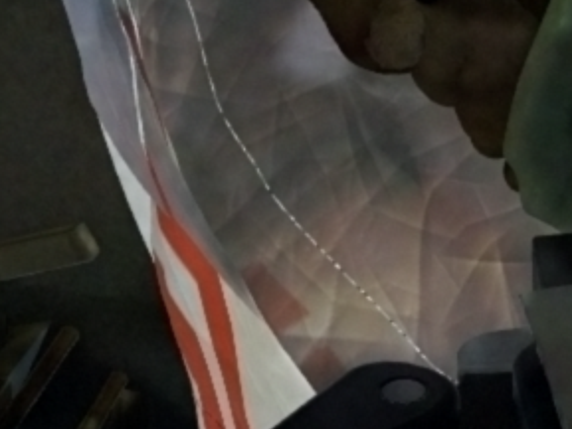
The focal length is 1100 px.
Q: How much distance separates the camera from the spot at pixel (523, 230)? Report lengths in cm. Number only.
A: 40.6
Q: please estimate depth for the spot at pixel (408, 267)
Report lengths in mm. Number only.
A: 398
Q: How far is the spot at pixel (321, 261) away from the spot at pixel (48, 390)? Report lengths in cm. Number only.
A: 144.5
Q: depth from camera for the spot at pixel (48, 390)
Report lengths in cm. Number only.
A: 175.3
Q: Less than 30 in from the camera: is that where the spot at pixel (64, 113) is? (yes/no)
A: No
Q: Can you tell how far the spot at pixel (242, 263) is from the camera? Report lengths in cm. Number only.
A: 35.2
